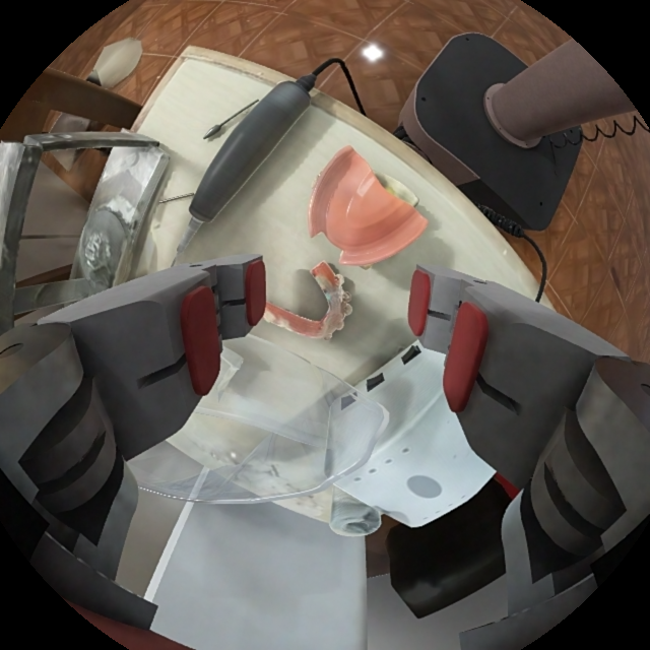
Prompt: how far is it pixel <330, 163> to the pink denture at <305, 327>
[inches] Digits only.
Response: 4.3

Prompt: how far is it pixel <480, 80> to the grey rotary handpiece at <208, 195>
[inches] Digits only.
Response: 29.4

Prompt: how far is it pixel <482, 156> to pixel <129, 331>
[inches] Digits only.
Response: 27.8

Prompt: how far is it pixel <403, 394> to pixel <461, 338>
[inches] Digits only.
Response: 3.6

Prompt: What is the depth value of the pink denture at <305, 327>, in inches? Digits only.
Response: 7.1

Prompt: Estimate the distance from the camera to the grey rotary handpiece at <208, 195>. [inches] Digits only.
Response: 5.5

Prompt: Find the depth of pixel <480, 80>. [inches] Digits only.
Response: 14.4

